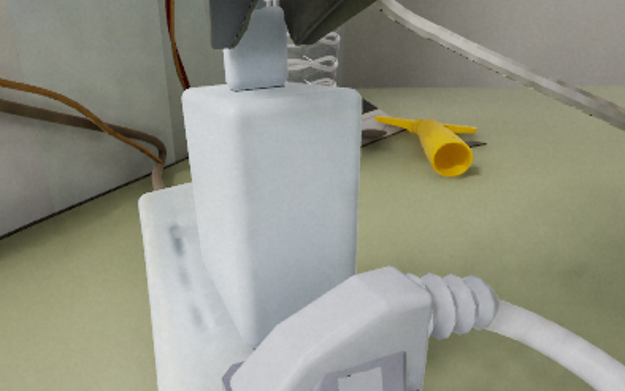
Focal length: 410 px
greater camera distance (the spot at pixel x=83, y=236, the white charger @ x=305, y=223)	the spot at pixel x=83, y=236
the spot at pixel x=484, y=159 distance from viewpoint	395 mm
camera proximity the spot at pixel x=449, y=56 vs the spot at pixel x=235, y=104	the spot at pixel x=235, y=104
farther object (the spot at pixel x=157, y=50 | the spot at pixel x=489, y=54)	the spot at pixel x=157, y=50
